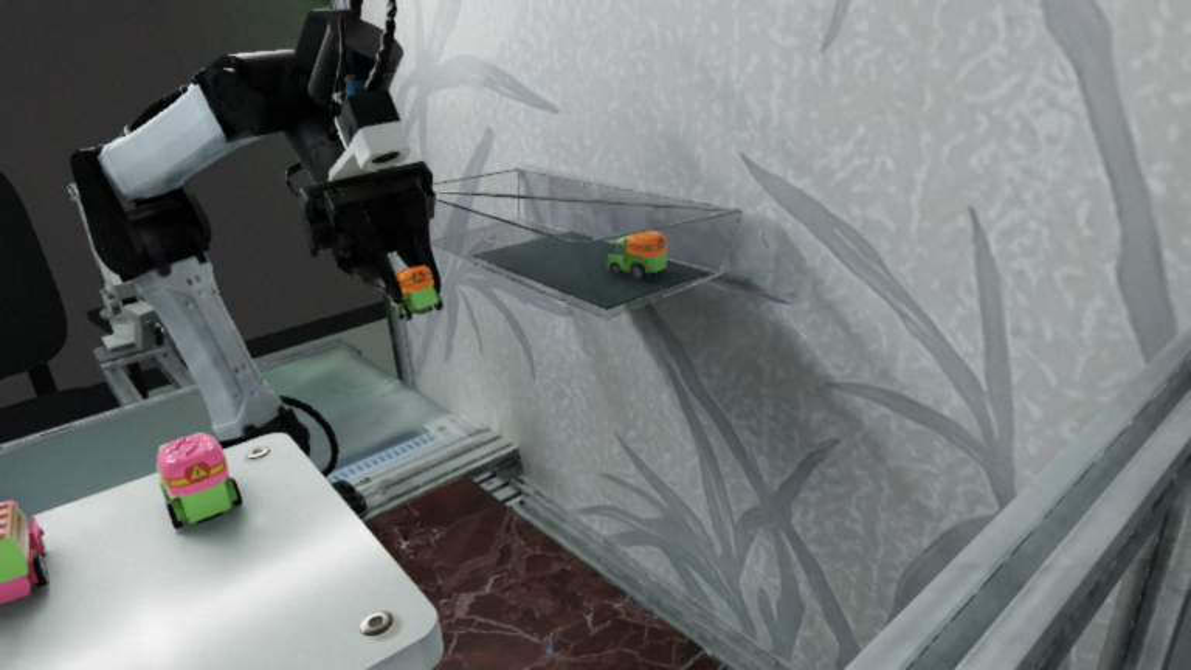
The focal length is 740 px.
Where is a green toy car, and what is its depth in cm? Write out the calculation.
Location: (414, 287)
Edge pixels: (405, 268), (420, 314)
Size in pixels = √((420 − 405)² + (314 − 268)²) = 48 px
Actual size ≈ 3.6 cm
Depth = focal length × actual size / size in pixels = 740 × 3.6 / 48 = 55.5 cm
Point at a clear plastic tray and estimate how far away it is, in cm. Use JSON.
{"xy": [520, 227], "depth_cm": 59.8}
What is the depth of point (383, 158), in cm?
52.6
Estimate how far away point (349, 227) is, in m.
0.548
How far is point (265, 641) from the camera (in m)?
0.265
